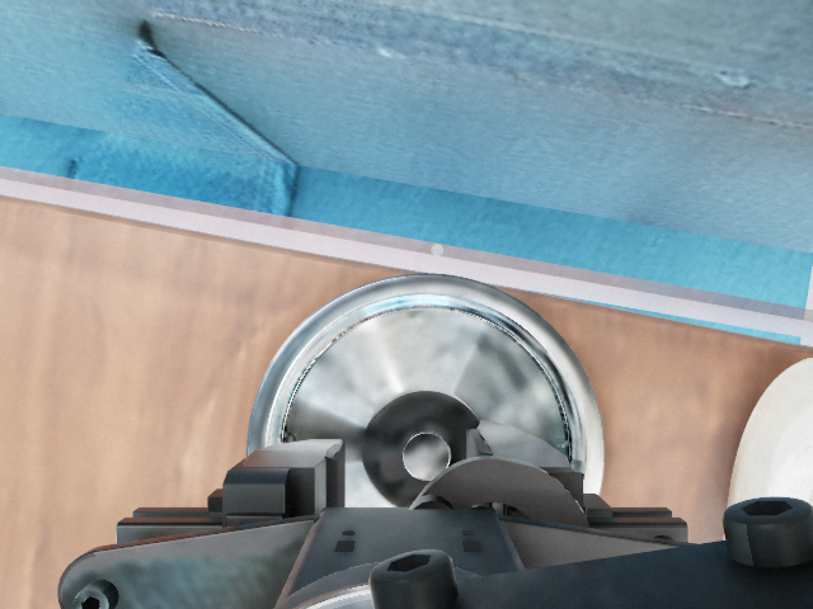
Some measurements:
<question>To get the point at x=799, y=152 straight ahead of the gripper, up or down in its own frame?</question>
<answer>up</answer>
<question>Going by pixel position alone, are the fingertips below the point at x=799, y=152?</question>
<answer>yes</answer>
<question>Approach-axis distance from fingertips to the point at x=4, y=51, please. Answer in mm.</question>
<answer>190</answer>
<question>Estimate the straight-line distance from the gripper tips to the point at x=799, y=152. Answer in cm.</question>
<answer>27.1</answer>
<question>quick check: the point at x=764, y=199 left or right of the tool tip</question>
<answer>right</answer>
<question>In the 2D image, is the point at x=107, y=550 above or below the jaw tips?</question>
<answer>below</answer>
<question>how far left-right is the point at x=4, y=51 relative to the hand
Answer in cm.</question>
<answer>21.5 to the left</answer>
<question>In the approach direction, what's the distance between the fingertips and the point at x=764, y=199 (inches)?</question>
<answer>8.4</answer>
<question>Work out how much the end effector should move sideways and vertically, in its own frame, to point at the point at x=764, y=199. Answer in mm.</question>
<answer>202 to the right, 106 up</answer>
